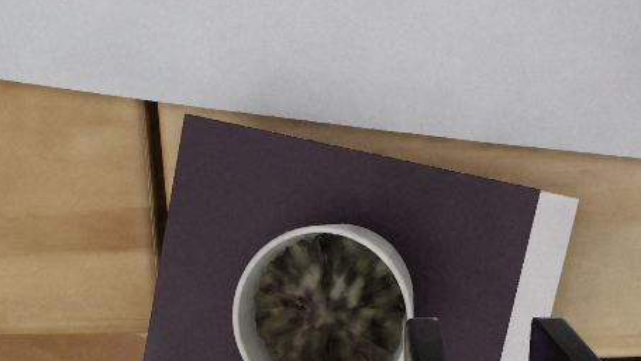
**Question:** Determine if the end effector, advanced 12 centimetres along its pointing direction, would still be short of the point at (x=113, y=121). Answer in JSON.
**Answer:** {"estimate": true}

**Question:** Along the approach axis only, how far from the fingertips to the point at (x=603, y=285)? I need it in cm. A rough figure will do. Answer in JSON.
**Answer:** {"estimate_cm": 21}

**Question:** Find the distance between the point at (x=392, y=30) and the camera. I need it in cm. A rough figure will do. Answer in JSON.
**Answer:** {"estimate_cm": 38}

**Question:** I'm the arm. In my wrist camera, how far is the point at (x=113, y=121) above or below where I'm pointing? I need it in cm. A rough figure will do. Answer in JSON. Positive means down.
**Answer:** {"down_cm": -3}

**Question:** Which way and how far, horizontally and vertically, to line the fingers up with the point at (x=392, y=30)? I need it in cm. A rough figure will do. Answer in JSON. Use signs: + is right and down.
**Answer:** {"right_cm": -1, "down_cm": -8}

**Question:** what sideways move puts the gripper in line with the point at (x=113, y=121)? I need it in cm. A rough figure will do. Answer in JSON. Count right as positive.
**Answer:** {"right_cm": -18}

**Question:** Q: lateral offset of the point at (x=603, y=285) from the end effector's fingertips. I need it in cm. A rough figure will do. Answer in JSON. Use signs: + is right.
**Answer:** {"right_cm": 12}

